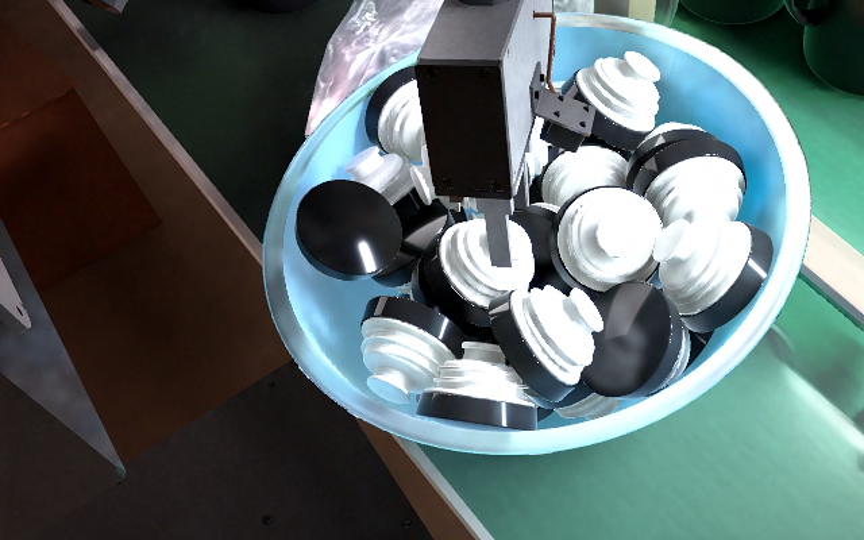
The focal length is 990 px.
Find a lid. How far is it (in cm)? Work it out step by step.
Location: (551, 350)
Endpoints: (508, 291), (583, 367)
Size in the image = sqrt((583 - 508)**2 + (367 - 291)**2) = 107 px
Real size ~ 6.8 cm
Depth = focal length * real size / size in the image = 990 * 6.8 / 107 = 62.9 cm
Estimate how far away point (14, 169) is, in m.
1.530
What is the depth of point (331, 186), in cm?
71.9
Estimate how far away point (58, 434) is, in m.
0.335
